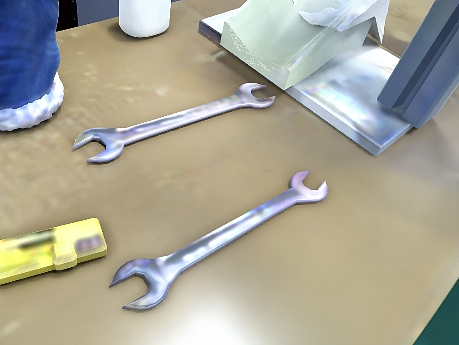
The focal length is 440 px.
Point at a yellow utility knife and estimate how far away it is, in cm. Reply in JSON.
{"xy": [84, 242], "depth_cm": 24.8}
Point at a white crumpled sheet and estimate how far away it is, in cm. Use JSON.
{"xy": [361, 11], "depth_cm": 40.2}
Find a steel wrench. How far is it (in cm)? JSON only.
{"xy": [118, 137], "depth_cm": 31.7}
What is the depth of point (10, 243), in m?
0.24
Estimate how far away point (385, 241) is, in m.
0.30
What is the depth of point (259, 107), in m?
0.38
